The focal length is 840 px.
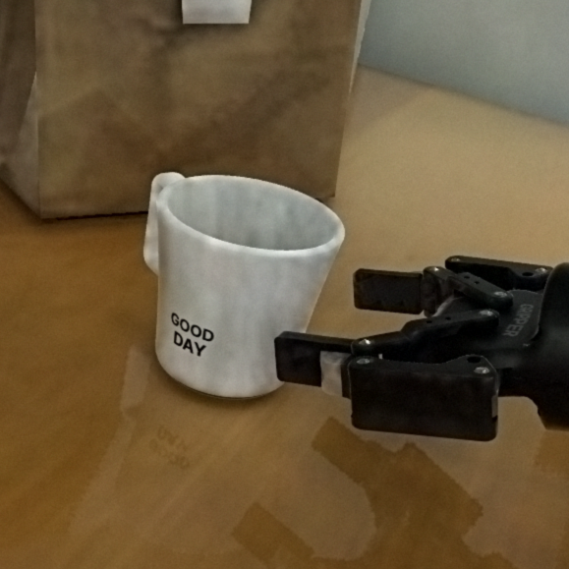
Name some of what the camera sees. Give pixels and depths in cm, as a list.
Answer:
- white mug [231, 312]: 40.1 cm

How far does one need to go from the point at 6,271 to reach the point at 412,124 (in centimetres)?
62.3

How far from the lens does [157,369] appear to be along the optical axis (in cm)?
44.6

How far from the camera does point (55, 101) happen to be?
543 millimetres

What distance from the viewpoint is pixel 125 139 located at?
0.576 m

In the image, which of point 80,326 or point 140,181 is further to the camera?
point 140,181

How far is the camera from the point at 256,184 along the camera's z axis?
1.514 feet

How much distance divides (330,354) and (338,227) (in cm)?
8.4

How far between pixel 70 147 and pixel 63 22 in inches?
3.23

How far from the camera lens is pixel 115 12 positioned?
542 mm

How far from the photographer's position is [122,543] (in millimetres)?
338

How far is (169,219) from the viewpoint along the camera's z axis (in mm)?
395

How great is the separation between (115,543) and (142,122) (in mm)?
323

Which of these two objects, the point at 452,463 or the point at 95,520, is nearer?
the point at 95,520

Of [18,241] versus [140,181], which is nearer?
[18,241]

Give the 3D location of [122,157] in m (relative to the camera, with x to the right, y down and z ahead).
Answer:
(-0.112, -0.088, 0.580)

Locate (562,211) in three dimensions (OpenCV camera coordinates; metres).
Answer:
(0.275, -0.072, 0.816)

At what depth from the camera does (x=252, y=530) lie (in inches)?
14.06
